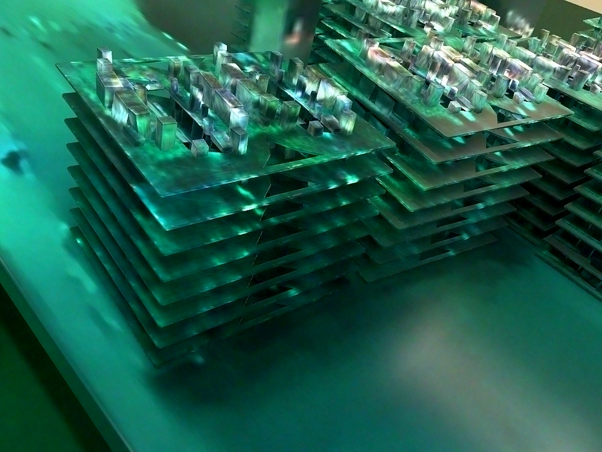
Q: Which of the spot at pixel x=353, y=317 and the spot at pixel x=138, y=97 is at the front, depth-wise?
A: spot at pixel x=138, y=97
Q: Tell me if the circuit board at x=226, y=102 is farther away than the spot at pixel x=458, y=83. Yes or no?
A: No
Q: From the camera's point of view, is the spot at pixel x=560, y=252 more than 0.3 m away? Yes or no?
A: Yes
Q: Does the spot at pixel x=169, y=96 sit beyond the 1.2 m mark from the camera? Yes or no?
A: No
